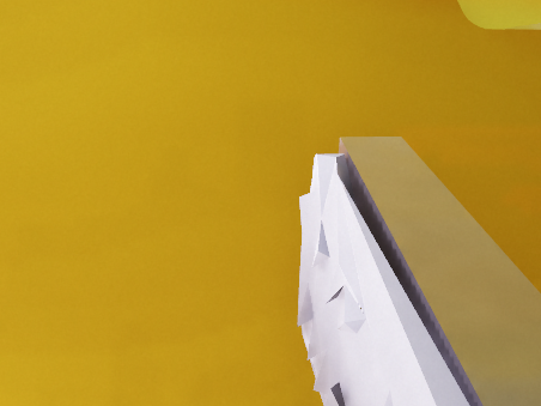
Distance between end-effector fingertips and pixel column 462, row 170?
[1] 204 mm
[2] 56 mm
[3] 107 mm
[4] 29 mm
3
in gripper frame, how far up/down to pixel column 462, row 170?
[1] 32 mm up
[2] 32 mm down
2
